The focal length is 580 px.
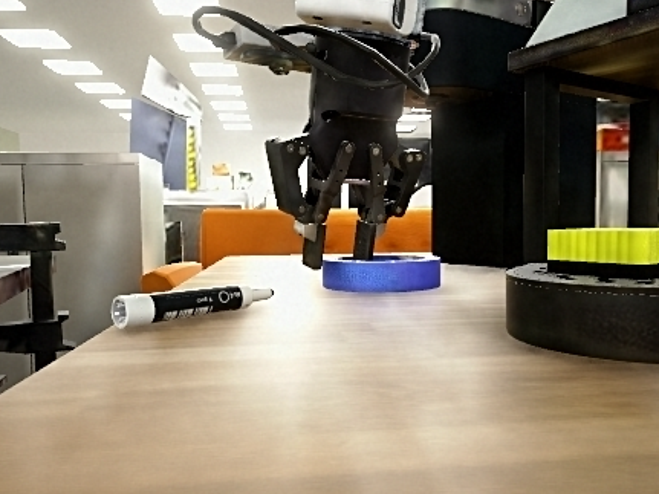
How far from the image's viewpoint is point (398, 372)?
0.735 ft

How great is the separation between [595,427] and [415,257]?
14.71 inches

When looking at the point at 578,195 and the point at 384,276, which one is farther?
the point at 578,195

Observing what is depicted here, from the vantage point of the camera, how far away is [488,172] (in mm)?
663

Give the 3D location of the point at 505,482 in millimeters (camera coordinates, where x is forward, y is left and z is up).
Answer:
(128, -40, -53)

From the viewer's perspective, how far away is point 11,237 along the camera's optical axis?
0.560 metres

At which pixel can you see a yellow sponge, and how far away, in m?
(653, 247), 0.247 m

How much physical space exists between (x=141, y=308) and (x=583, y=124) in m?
0.603

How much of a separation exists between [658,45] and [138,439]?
43.1 centimetres

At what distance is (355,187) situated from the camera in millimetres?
494

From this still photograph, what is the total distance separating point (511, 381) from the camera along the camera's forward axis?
0.682 feet

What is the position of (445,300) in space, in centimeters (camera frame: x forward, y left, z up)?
(41.9, -8.5, -3.9)

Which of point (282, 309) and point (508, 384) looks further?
point (282, 309)

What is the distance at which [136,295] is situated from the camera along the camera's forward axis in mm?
330

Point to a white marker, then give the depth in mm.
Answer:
[187,308], 349 mm

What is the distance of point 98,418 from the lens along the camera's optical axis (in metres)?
0.179

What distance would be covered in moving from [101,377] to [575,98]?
66.0 cm

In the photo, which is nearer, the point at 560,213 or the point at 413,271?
the point at 413,271

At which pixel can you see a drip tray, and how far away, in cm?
(542,308), 25.0 cm

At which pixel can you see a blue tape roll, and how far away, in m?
(366, 279), 0.463 m

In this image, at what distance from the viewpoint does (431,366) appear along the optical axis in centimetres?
23.2
